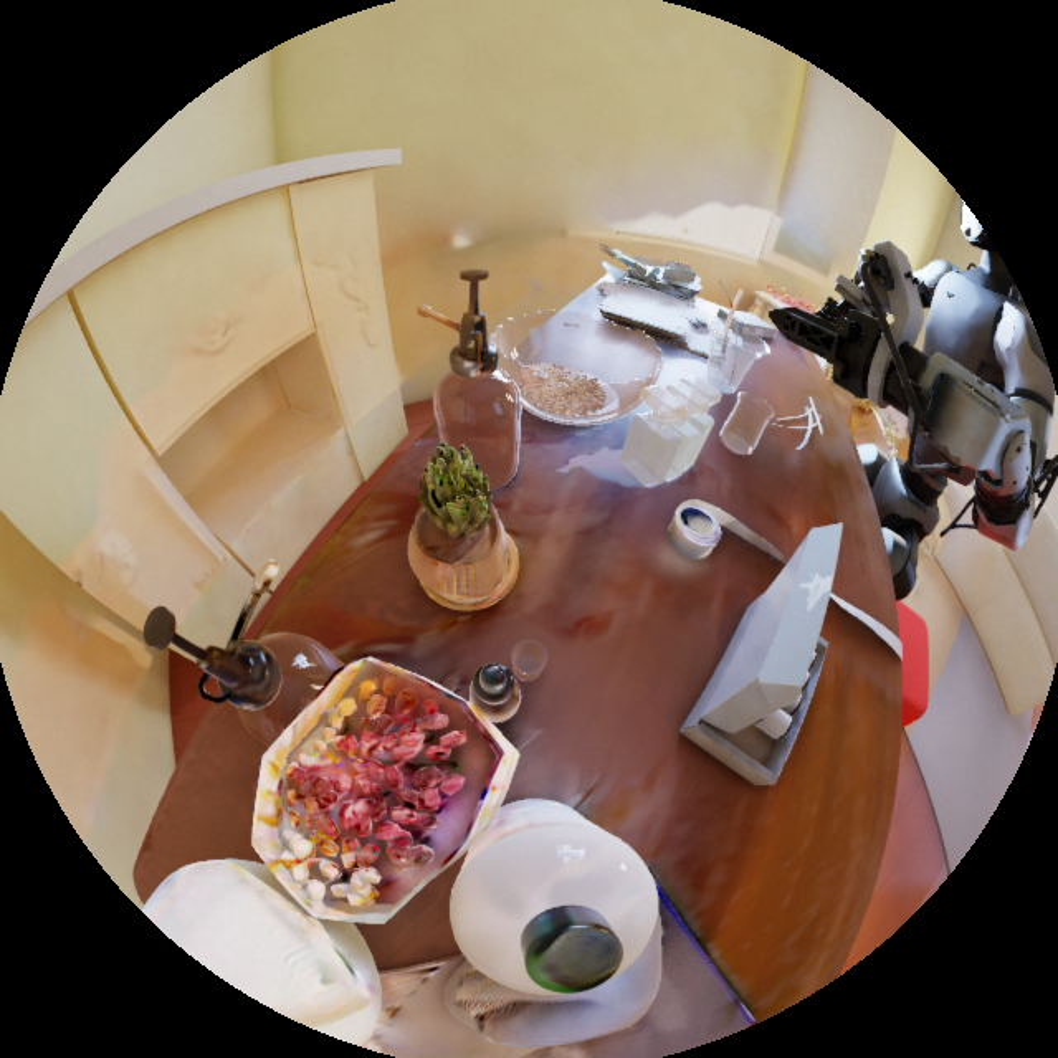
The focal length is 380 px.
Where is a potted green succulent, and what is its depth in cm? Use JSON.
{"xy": [452, 554], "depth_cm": 23.8}
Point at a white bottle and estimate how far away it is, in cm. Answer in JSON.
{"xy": [653, 460], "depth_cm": 32.4}
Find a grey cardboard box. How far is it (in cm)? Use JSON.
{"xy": [724, 728], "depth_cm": 19.0}
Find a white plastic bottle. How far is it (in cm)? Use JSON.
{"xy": [490, 910], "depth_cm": 7.1}
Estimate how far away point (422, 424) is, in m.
1.460
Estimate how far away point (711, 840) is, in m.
0.172
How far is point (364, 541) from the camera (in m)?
0.298
